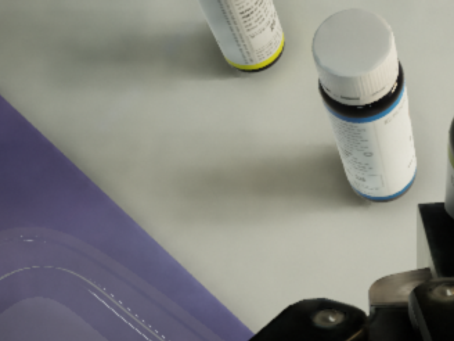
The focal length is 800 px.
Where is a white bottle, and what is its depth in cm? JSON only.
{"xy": [370, 143], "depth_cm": 22.6}
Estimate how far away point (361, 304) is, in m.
0.255
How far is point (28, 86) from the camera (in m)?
0.308
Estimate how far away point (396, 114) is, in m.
0.219
